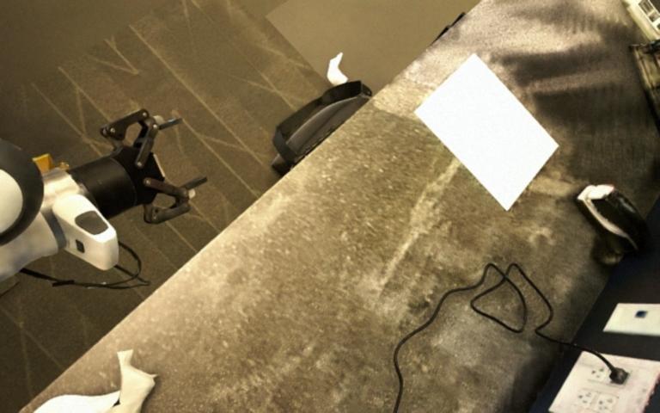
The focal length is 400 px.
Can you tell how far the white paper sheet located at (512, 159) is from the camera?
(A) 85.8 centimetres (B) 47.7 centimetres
(A) 85.8 centimetres
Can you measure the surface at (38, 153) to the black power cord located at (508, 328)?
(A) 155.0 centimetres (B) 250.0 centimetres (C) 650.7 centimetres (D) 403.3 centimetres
(A) 155.0 centimetres
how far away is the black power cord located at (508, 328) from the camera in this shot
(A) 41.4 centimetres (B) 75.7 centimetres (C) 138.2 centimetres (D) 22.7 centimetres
(B) 75.7 centimetres
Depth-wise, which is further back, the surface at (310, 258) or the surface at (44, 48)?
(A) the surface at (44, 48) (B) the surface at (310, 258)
(A) the surface at (44, 48)
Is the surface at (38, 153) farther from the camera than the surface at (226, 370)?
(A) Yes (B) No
(A) Yes
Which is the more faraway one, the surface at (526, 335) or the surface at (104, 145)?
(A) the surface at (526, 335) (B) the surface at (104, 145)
(B) the surface at (104, 145)
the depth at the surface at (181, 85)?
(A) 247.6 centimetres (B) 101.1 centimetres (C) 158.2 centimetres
(C) 158.2 centimetres
